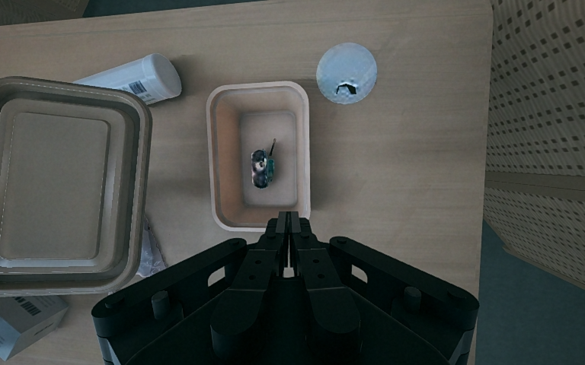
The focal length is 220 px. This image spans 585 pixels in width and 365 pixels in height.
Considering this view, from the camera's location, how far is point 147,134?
0.641ft

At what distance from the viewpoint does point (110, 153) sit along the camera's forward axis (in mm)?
187

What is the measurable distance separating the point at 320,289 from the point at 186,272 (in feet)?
0.177

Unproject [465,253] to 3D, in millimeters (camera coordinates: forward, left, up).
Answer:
(286, -228, -94)

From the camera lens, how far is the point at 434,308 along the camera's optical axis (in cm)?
7.2

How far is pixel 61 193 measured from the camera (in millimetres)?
177

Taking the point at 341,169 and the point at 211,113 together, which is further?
the point at 341,169

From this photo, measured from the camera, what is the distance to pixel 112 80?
267 mm

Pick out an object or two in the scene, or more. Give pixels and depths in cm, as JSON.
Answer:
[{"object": "small gadget", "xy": [261, 178], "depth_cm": 27.2}]

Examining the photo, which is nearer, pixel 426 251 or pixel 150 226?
pixel 426 251

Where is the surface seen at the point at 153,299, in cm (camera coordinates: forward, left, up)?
(7.2, 4.6, -3.9)

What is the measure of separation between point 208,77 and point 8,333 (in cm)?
46.7

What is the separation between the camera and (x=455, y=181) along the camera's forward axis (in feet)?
0.915

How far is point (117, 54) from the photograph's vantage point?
0.318 metres

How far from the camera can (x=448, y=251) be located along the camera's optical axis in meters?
0.288

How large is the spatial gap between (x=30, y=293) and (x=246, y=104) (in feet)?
0.864

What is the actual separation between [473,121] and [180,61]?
397mm

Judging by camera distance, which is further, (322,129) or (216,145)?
(322,129)
